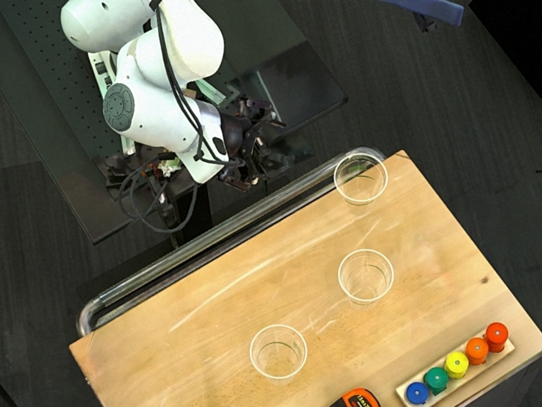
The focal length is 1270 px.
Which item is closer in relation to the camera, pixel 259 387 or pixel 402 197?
pixel 259 387

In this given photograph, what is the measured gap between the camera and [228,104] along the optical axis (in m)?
2.497

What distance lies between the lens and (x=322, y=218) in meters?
2.297

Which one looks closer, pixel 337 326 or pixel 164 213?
pixel 337 326

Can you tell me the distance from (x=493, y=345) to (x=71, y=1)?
0.916 m

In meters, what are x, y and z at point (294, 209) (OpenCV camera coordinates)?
(0.044, 0.011, 2.379)

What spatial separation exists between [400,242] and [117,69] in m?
0.636

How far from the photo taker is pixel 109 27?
212.4 cm

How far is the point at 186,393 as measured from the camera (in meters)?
2.169

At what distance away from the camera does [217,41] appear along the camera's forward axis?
187.6 centimetres

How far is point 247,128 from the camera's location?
6.710 ft

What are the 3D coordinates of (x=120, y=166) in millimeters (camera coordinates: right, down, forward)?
(-289, -71, 2439)

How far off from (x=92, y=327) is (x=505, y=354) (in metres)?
0.736

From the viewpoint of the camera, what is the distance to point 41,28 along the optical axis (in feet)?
8.437

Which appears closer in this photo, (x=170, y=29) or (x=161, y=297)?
(x=170, y=29)

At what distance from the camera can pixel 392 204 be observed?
230.5 cm

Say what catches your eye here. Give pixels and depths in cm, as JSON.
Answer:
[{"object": "clear cup", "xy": [362, 182], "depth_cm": 229.7}]

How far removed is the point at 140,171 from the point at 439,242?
23.28 inches
